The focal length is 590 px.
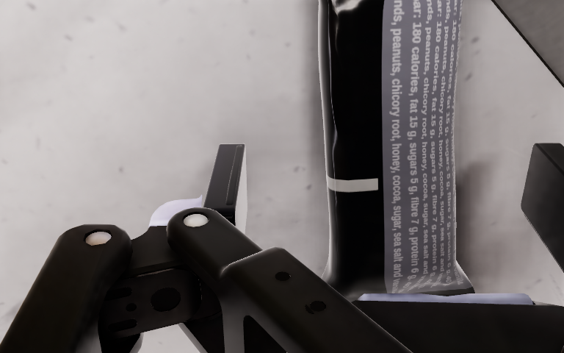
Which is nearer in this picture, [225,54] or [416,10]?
[416,10]

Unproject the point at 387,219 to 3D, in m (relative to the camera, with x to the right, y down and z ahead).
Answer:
(0.032, 0.013, 0.177)

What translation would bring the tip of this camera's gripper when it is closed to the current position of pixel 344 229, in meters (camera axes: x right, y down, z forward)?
(-0.010, 0.021, 0.007)

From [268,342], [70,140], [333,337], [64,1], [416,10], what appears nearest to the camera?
[333,337]

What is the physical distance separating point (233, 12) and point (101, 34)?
1.56 inches

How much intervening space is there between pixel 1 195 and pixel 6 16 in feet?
0.202

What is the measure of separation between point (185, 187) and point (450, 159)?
0.086m

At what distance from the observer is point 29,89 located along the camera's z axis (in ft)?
0.595

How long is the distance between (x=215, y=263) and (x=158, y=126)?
92 mm

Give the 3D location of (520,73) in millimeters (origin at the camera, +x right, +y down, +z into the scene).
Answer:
(72, -31, 178)

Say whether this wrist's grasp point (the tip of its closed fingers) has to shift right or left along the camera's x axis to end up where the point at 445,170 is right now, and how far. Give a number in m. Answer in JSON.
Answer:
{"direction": "right", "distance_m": 0.019}

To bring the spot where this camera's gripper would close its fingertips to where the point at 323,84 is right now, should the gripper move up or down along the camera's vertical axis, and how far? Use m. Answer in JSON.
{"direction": "up", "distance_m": 0.020}

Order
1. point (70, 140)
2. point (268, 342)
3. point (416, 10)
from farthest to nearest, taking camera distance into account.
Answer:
point (70, 140) > point (416, 10) > point (268, 342)

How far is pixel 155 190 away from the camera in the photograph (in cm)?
19.7

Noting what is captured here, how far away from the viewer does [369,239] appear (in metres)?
0.180

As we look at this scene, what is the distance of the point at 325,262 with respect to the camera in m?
0.210

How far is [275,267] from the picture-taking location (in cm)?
9.7

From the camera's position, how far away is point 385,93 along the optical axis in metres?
0.159

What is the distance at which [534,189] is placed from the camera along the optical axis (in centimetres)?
15.8

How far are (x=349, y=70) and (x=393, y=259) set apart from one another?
6.4cm

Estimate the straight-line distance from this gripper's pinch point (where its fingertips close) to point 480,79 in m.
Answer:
0.040

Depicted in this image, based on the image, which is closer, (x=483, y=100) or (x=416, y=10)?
(x=416, y=10)

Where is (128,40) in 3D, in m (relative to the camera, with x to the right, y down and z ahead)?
(-0.046, -0.040, 0.174)

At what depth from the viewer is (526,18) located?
168 millimetres

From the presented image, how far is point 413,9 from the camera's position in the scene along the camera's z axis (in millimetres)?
149

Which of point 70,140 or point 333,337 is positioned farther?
point 70,140

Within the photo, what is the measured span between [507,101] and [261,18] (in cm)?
8.0
